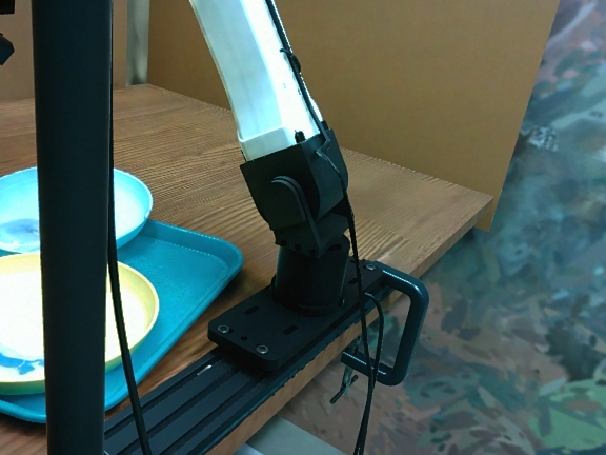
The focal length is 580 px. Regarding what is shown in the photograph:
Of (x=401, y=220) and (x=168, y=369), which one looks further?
(x=401, y=220)

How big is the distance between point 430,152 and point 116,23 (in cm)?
67.7

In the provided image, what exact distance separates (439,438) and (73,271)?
3.698ft

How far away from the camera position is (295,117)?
1.490 ft

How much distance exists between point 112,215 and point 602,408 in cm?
101.5

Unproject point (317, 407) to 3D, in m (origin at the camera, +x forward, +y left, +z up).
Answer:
(1.380, -0.034, -0.427)

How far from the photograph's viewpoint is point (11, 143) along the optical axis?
2.866 feet

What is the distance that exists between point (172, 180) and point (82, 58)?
630 mm

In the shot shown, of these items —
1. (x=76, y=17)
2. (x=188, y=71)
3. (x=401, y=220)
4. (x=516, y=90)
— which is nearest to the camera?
(x=76, y=17)

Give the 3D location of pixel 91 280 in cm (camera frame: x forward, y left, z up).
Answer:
(25.5, 9.1, -2.3)

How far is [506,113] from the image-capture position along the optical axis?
924 millimetres

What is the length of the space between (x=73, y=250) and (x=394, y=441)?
1.180 meters

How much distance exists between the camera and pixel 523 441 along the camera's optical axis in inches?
43.73

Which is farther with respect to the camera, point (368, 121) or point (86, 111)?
point (368, 121)

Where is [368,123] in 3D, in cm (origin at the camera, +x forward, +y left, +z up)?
(106.0, -12.1, 19.1)

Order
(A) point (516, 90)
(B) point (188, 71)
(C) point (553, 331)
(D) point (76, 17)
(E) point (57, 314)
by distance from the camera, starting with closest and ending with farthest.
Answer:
(D) point (76, 17), (E) point (57, 314), (A) point (516, 90), (C) point (553, 331), (B) point (188, 71)

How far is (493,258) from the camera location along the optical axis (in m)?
1.034

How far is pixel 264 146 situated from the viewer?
462 mm

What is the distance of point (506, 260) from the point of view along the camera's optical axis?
102.2cm

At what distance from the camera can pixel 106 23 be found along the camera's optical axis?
0.217 metres

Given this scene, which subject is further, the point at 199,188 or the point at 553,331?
the point at 553,331

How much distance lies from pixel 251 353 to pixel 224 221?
1.034 feet

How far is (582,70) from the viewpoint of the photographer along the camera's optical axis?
2.848ft
